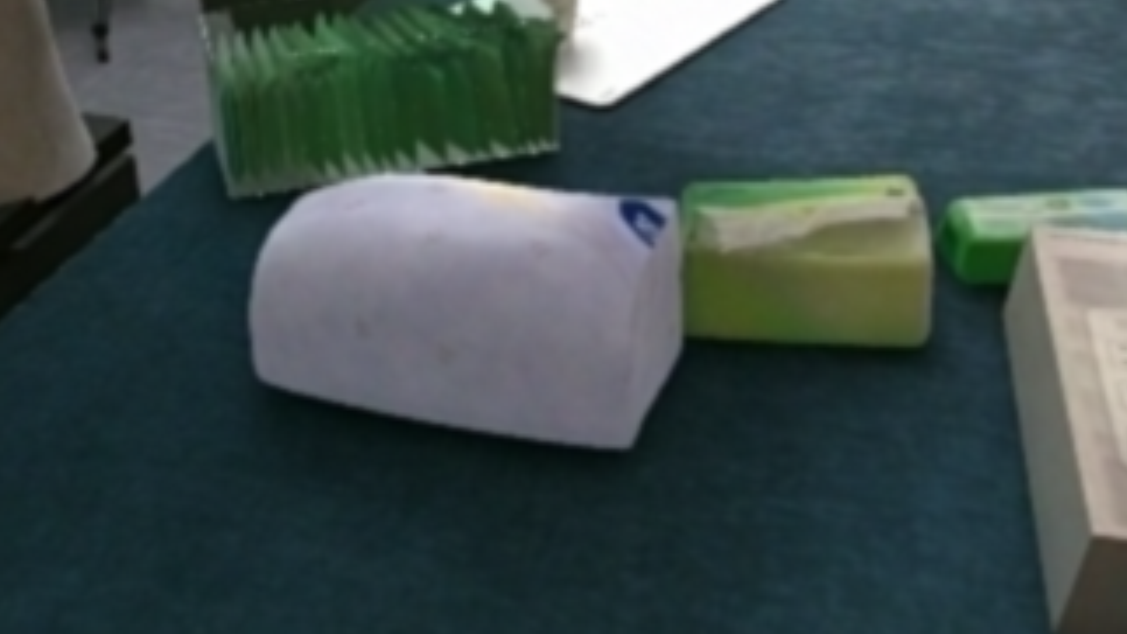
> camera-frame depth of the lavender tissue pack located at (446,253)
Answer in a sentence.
The camera is 649 mm from the lavender tissue pack located at (446,253).
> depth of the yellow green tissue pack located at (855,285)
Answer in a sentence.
The camera is 721 mm from the yellow green tissue pack located at (855,285).
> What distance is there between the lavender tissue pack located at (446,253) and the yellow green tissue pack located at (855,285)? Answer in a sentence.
I'd say 229 mm.
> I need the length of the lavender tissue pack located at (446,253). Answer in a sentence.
I make the lavender tissue pack located at (446,253) about 222 mm.
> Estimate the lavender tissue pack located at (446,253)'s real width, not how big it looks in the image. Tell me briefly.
Just about 122 mm.
